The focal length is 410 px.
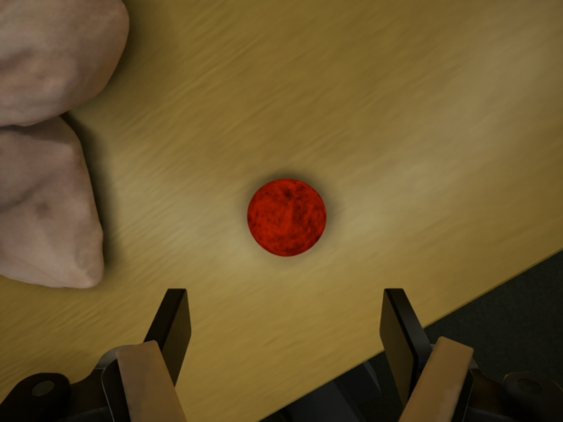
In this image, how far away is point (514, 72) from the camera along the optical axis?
21.6cm

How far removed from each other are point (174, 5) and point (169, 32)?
1.3cm

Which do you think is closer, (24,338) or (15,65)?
(15,65)

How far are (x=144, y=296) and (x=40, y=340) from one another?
8.3 cm

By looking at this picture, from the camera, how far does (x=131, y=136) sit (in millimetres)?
228

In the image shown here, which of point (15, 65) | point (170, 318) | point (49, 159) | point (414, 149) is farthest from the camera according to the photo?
point (414, 149)

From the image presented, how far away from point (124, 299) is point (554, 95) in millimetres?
279

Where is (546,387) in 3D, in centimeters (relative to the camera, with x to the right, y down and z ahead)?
(6.7, 4.4, 10.4)

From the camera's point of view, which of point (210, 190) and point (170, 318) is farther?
point (210, 190)

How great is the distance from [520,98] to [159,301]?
0.244m

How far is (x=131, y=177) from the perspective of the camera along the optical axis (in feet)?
0.776

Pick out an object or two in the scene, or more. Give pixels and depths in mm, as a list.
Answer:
- red ball [290,216]: 210 mm

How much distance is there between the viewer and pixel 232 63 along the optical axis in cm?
21.3

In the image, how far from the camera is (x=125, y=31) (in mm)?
188

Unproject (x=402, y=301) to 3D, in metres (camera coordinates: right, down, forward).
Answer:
(0.042, 0.031, 0.143)

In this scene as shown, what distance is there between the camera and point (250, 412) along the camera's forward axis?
308mm

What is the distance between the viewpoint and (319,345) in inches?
11.20

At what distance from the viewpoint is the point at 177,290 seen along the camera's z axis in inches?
5.88
